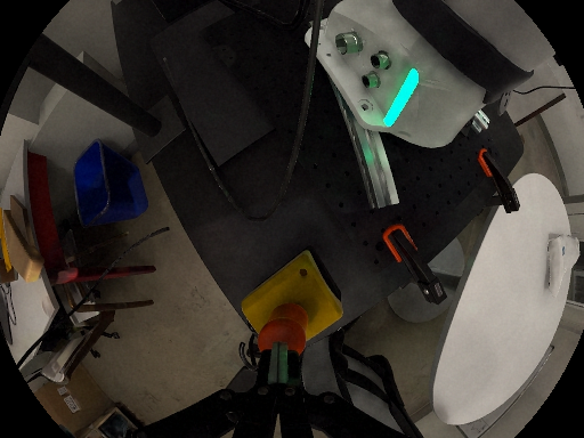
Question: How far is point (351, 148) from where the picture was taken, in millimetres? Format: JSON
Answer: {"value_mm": 228}

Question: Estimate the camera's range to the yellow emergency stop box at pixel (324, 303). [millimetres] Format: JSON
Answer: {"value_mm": 176}

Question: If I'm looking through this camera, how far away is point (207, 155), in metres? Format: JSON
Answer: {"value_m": 0.24}

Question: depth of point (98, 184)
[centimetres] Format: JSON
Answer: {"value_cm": 87}

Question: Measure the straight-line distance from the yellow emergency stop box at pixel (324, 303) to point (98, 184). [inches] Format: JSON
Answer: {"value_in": 54}

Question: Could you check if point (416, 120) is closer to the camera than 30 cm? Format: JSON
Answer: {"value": true}

